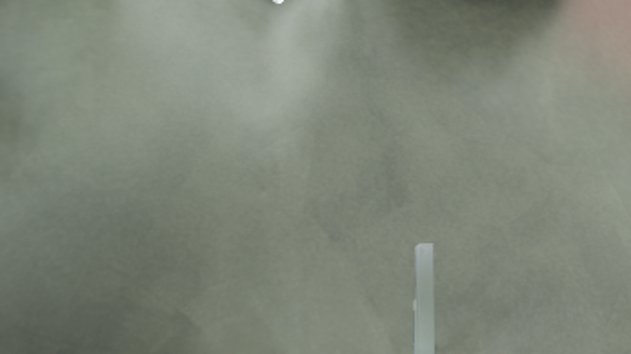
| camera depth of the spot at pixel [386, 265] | 39 cm |
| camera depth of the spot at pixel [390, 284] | 38 cm |
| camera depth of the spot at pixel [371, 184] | 42 cm |
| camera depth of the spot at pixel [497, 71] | 49 cm |
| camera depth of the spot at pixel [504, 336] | 37 cm |
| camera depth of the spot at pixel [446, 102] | 46 cm |
